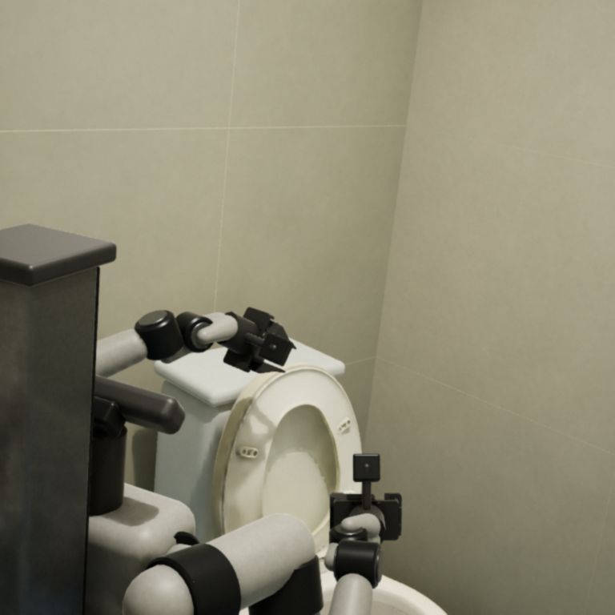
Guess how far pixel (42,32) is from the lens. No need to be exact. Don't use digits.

one hundred sixty-seven centimetres

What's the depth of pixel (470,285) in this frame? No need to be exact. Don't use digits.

two hundred thirty-five centimetres

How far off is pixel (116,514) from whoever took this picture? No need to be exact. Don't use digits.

one hundred nine centimetres

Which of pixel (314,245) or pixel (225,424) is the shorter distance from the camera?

pixel (225,424)

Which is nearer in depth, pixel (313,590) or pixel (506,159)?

pixel (313,590)

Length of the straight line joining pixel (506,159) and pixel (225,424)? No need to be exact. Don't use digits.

ninety-two centimetres

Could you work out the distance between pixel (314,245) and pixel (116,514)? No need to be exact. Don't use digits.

one hundred twenty-nine centimetres

